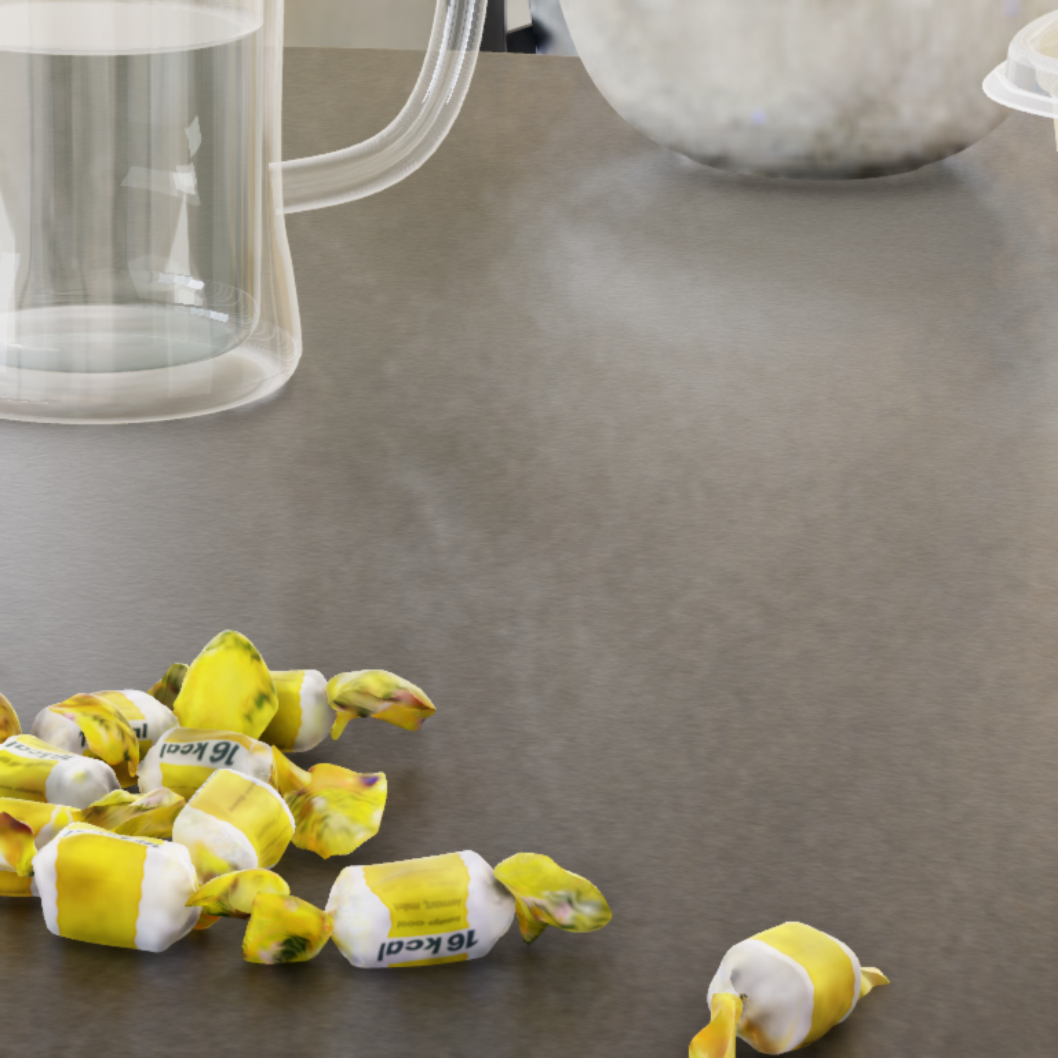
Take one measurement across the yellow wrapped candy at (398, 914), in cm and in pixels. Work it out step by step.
Real span ≈ 5.3 cm
Endpoints: (245, 935), (596, 887)
Span in pixels = √((596 - 245)² + (935 - 887)²) = 354 px
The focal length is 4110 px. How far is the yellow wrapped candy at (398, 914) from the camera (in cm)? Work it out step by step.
Distance = focal length × real span / span in pixels = 4110 × 5.3 / 354 = 61.5 cm
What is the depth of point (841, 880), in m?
0.653
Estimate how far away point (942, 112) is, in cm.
114.5
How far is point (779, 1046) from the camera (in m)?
0.584
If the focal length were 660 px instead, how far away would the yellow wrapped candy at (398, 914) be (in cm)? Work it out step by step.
Distance = focal length × real span / span in pixels = 660 × 5.3 / 354 = 9.9 cm
